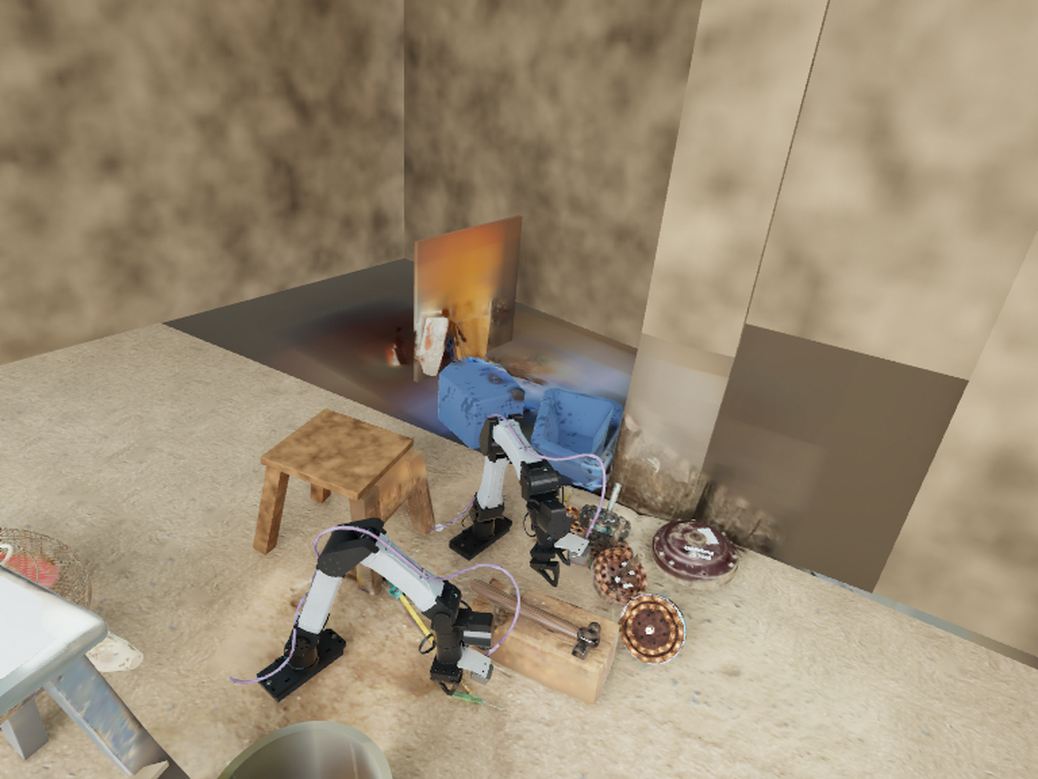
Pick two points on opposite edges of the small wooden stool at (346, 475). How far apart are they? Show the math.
Physical size ≈ 43.3 cm
Edge pixels: (263, 485), (425, 466)
Size in pixels = √((425 − 263)² + (485 − 466)²) = 163 px
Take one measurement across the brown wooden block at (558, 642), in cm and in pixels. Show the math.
Physical size ≈ 19.5 cm
Edge pixels: (541, 682), (575, 606)
Size in pixels = √((575 − 541)² + (682 − 606)²) = 83 px
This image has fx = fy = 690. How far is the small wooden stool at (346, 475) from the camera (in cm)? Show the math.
Distance = focal length × physical size ÷ size in pixels = 690 × 43.3 ÷ 163 = 183.3 cm
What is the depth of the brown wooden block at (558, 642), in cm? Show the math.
Distance = focal length × physical size ÷ size in pixels = 690 × 19.5 ÷ 83 = 162.1 cm
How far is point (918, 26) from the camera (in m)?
1.466
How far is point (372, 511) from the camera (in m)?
1.745
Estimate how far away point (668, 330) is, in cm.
198.7
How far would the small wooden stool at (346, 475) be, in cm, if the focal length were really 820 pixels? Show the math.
Distance = focal length × physical size ÷ size in pixels = 820 × 43.3 ÷ 163 = 217.8 cm
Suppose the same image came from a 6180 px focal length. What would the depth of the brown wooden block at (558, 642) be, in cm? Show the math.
Distance = focal length × physical size ÷ size in pixels = 6180 × 19.5 ÷ 83 = 1451.9 cm
